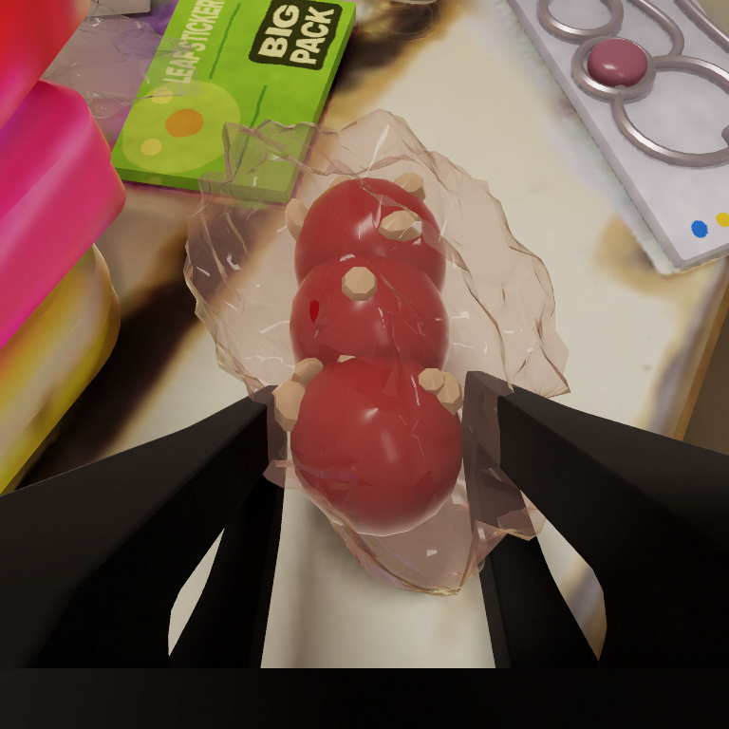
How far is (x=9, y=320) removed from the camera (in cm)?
11.4

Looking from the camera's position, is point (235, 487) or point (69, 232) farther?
point (69, 232)

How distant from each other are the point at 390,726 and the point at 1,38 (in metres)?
0.11

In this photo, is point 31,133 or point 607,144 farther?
point 607,144

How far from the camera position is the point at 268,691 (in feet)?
0.10

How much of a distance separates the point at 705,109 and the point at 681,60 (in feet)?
0.05

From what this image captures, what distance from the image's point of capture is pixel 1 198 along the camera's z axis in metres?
0.10

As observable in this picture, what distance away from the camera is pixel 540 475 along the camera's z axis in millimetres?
68

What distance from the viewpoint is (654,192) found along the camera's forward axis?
16.2 centimetres

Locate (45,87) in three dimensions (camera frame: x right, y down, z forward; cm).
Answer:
(-5.4, -4.7, 10.8)

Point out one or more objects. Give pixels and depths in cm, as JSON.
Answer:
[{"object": "clear plastic bag", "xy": [389, 362], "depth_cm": 8.5}]

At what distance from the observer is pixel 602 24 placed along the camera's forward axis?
0.19 m

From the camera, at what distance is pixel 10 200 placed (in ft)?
0.33

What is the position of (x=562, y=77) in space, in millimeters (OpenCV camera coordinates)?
(56, -81, 180)

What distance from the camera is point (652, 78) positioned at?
17.4cm

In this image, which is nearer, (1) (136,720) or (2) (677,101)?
(1) (136,720)

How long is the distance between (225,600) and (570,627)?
47 millimetres
